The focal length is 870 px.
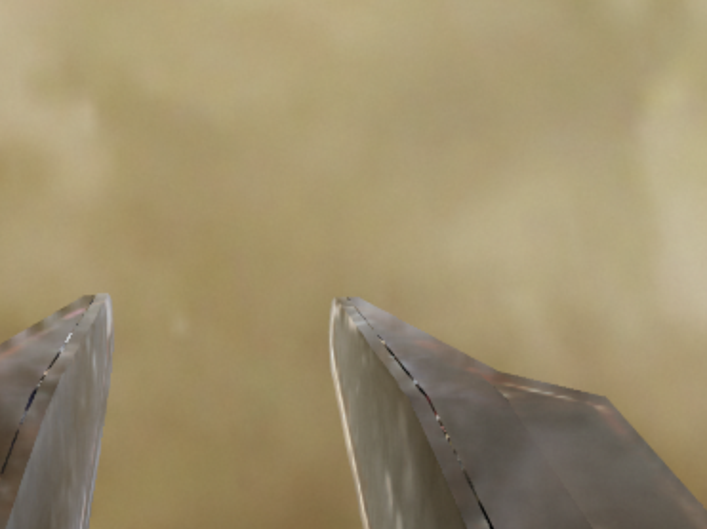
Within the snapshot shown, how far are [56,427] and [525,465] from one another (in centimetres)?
2.8

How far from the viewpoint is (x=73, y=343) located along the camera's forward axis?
2.54 inches

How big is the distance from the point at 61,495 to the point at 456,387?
0.027 m

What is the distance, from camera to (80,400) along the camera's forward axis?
2.54 inches

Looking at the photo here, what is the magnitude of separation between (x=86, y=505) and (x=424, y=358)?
29mm

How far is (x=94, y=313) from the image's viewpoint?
7.5cm

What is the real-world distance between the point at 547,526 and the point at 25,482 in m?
0.027

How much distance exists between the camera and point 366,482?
71 millimetres

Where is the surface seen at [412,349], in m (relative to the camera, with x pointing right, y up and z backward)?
(0.004, -0.007, -0.068)

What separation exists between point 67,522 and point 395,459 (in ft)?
0.075

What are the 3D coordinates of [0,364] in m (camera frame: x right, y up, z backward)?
(-0.025, -0.007, -0.058)

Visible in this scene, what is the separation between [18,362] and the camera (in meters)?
0.059

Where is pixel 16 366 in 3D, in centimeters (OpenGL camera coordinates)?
(-2.3, -0.7, -5.8)

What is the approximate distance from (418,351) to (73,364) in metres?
0.026

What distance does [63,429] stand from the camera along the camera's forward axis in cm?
5.7

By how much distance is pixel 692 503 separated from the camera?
0.048m

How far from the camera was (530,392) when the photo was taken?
2.30 inches

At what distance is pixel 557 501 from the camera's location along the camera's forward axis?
0.047m
